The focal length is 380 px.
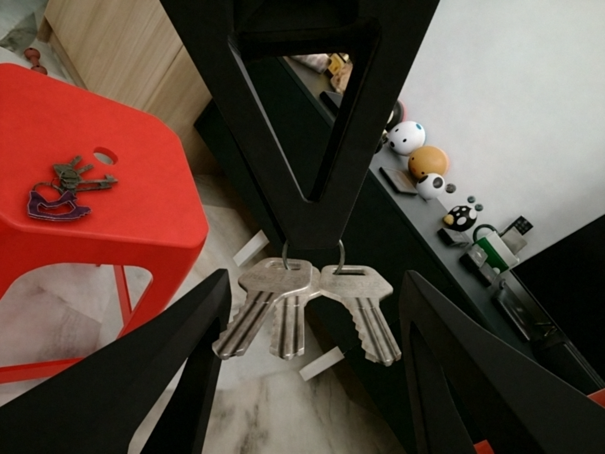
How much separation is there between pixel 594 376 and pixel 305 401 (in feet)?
2.318

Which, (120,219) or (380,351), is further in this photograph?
(120,219)

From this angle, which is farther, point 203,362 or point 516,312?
point 516,312

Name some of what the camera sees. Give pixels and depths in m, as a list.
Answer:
- silver keys [290, 291]: 0.106 m

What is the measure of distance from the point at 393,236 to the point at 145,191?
54.8 centimetres

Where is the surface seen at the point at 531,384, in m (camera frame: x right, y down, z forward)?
(0.036, 0.025, 0.059)

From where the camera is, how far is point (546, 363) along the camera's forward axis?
0.842 m

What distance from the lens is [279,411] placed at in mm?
1010

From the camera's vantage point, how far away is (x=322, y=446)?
103.5cm

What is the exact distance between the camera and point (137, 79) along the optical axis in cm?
102.0

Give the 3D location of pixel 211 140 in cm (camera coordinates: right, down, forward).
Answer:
(-27.2, -25.9, 112.7)

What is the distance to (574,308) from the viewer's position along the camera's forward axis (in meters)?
0.922

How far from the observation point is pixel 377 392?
3.033 ft

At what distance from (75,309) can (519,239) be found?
114.8cm

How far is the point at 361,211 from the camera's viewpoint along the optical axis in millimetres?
897

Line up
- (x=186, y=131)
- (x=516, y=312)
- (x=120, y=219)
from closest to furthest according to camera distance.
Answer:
(x=120, y=219)
(x=516, y=312)
(x=186, y=131)

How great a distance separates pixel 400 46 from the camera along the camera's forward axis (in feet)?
0.292

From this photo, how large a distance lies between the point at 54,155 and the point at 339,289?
0.474 m
